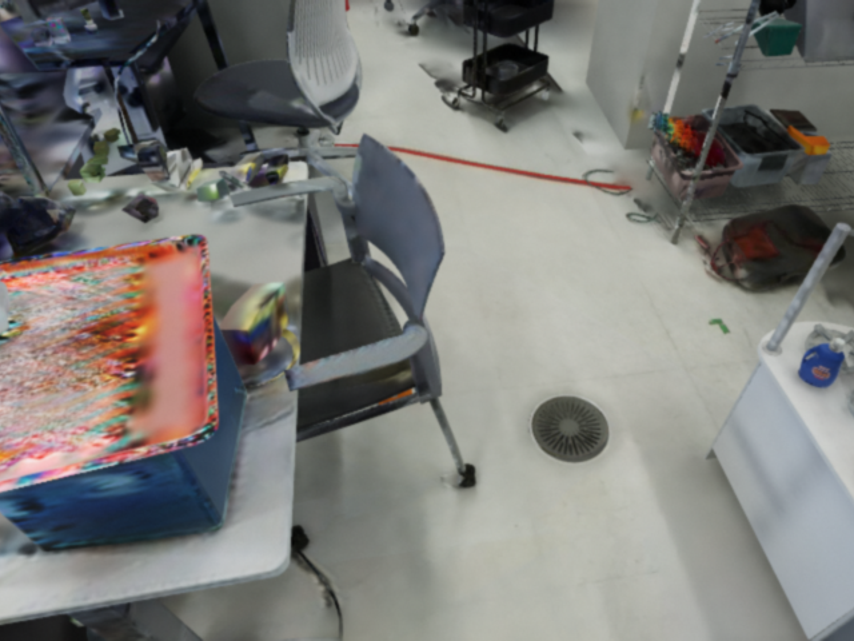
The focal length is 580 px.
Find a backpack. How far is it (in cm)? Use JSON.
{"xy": [745, 243], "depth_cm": 212.1}
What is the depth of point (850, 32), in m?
1.869
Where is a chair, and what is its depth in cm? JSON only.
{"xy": [319, 34], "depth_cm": 198.7}
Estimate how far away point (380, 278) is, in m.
1.528
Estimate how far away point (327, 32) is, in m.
2.029
